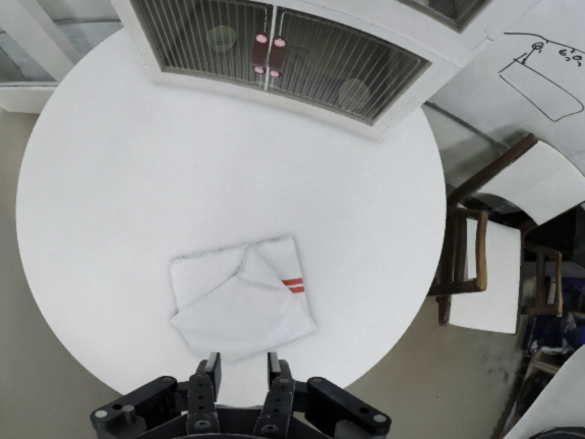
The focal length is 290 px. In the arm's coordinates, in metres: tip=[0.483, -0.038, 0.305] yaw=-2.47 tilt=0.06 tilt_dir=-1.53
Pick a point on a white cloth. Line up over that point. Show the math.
White cloth: at (228, 288)
Where the gripper would land: (246, 300)
Gap right in the picture ≈ -0.031 m
Gap up in the picture ≈ 0.019 m
Picture right, in the arm's axes = (cos(yaw), sin(yaw)) = (cos(-2.47), sin(-2.47)) = (-0.783, -0.622)
Picture up, in the arm's axes = (-sin(yaw), cos(yaw)) = (0.622, -0.783)
Move = gap right × picture right + gap up × picture up = -0.031 × (-0.783, -0.622) + 0.019 × (0.622, -0.783) = (0.036, 0.004) m
Target = tip + move = (0.483, -0.038) + (0.036, 0.004) = (0.519, -0.034) m
Length of the move = √(0.036² + 0.004²) = 0.036 m
Lined up before the move (within 0.02 m)? 0.036 ≥ 0.02, so no
